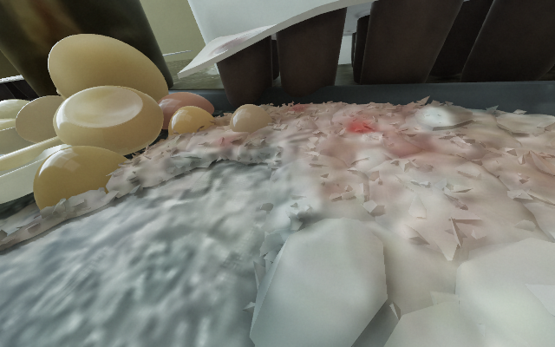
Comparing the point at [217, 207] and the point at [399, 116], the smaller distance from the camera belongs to the point at [217, 207].
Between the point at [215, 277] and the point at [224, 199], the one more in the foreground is the point at [215, 277].
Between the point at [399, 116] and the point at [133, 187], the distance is 12 centimeters.
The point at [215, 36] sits 30 centimeters from the camera.
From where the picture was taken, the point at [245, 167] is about 8 centimeters away.
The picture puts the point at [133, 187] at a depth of 8 centimeters.
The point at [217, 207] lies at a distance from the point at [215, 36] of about 34 centimeters.
